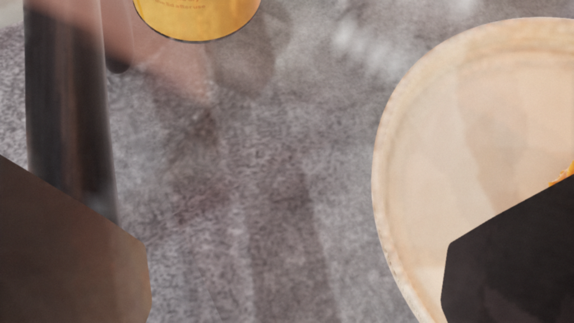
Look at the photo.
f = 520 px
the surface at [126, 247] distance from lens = 7.1 centimetres
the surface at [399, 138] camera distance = 24.2 centimetres
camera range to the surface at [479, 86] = 25.9 centimetres
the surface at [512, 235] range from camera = 5.9 centimetres
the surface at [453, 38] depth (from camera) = 24.6 centimetres
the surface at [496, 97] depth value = 25.6 centimetres
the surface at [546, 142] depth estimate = 24.8 centimetres
